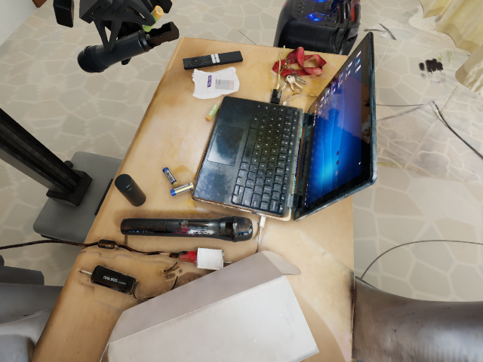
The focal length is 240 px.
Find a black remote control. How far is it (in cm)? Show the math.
Location: (196, 60)
Endpoints: (183, 64), (242, 56)
Size in pixels = √((242 − 183)² + (64 − 56)²) = 60 px
True size ≈ 17.2 cm
Distance from the camera = focal length × true size ÷ size in pixels = 240 × 17.2 ÷ 60 = 68.8 cm
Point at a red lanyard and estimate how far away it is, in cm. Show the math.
Location: (294, 56)
Endpoints: (280, 61), (325, 61)
Size in pixels = 325 − 280 = 45 px
True size ≈ 12.1 cm
Distance from the camera = focal length × true size ÷ size in pixels = 240 × 12.1 ÷ 45 = 64.5 cm
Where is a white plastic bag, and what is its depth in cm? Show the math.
Location: (216, 84)
Endpoints: (194, 84), (239, 82)
Size in pixels = √((239 − 194)² + (84 − 82)²) = 45 px
True size ≈ 12.0 cm
Distance from the camera = focal length × true size ÷ size in pixels = 240 × 12.0 ÷ 45 = 64.0 cm
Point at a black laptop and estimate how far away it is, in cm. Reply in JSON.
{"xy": [248, 184], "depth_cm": 49.9}
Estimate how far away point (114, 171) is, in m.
1.228
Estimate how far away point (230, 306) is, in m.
0.332
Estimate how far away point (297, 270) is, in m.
0.382
